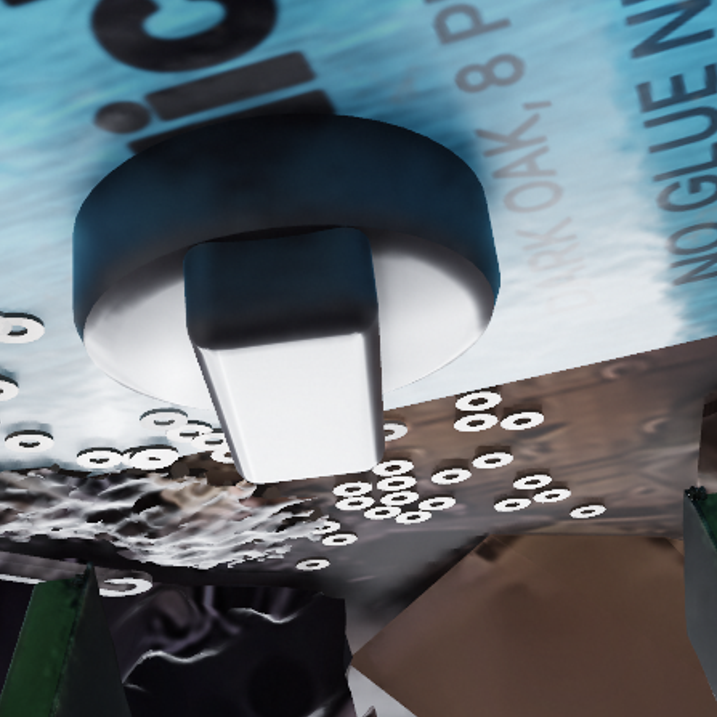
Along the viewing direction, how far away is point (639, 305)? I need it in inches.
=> 8.8in.
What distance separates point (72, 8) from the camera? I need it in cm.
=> 13.7cm.
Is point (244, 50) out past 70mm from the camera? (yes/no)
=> Yes.
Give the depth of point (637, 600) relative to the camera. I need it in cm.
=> 35.9cm.
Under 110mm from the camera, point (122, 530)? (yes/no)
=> No.
